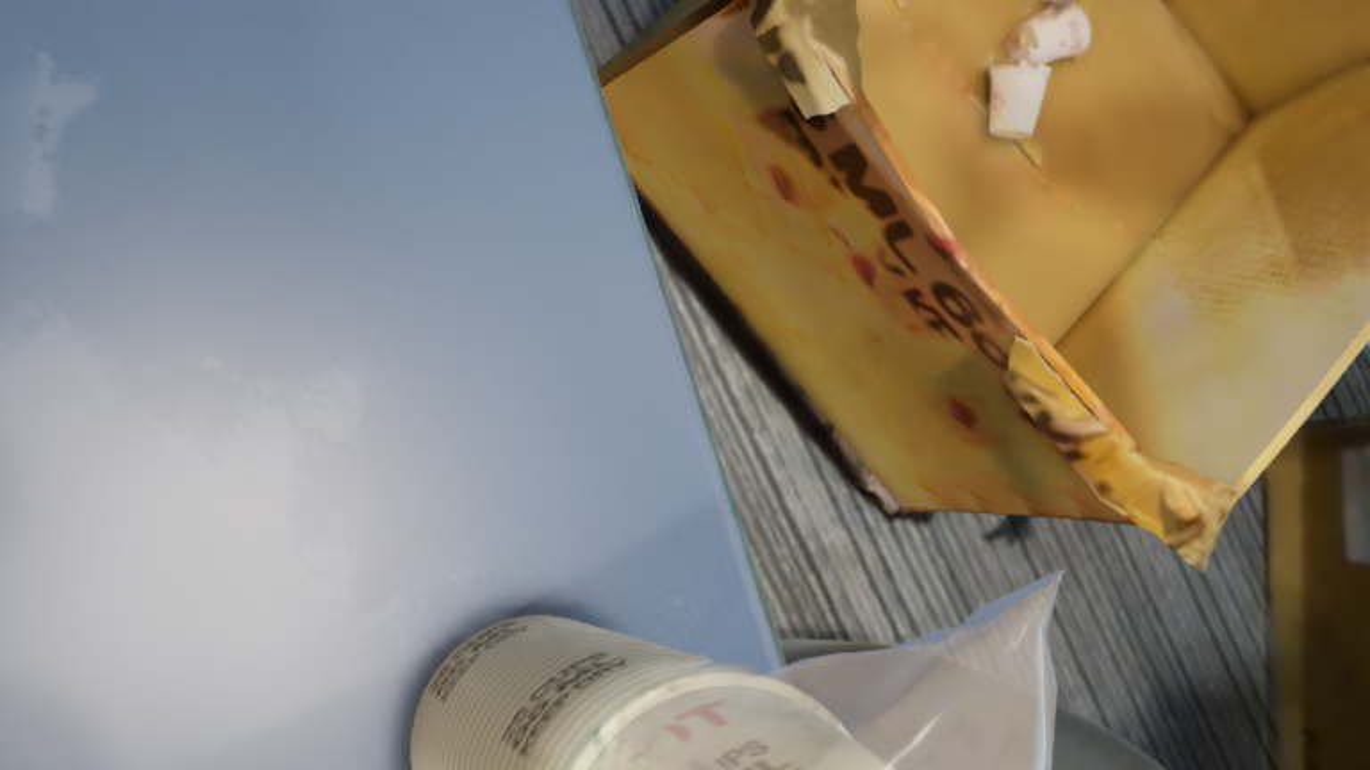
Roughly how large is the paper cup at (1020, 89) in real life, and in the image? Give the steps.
True span: about 7.3 cm
Opposite edges: (1020, 59), (1020, 138)
Span in the image = 138 - 59 = 79 px
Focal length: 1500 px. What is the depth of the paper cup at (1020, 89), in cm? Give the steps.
Depth = focal length * true span / span in the image = 1500 * 7.3 / 79 = 138.6 cm
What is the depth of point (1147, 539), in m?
1.449
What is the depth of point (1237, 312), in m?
1.201
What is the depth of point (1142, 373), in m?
1.232
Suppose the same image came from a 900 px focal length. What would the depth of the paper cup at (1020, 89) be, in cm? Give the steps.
Depth = focal length * true span / span in the image = 900 * 7.3 / 79 = 83.2 cm
